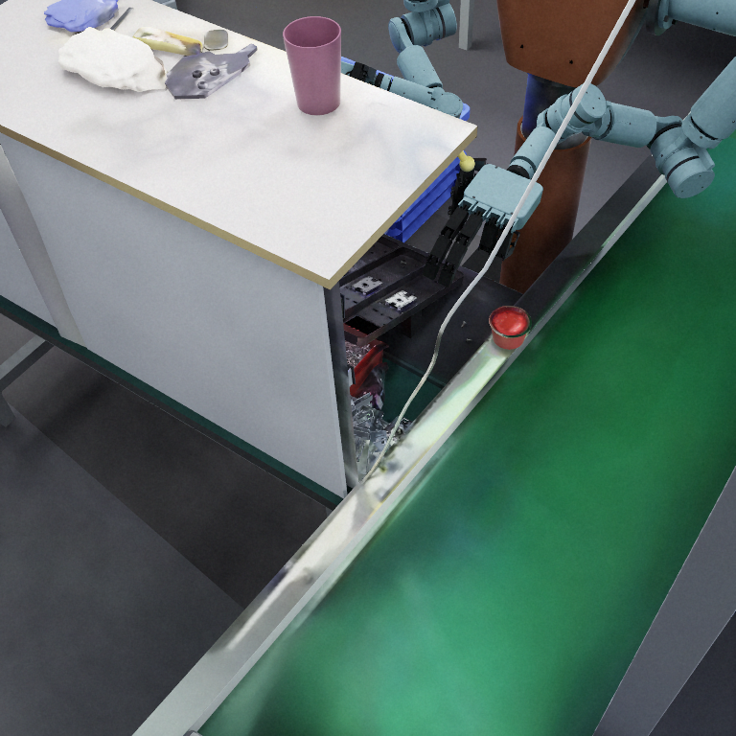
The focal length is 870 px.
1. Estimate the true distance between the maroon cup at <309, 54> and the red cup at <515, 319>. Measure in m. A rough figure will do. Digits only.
0.6
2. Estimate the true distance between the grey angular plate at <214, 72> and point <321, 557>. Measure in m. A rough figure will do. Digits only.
0.7
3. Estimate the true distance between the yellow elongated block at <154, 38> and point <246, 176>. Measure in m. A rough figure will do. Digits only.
0.3
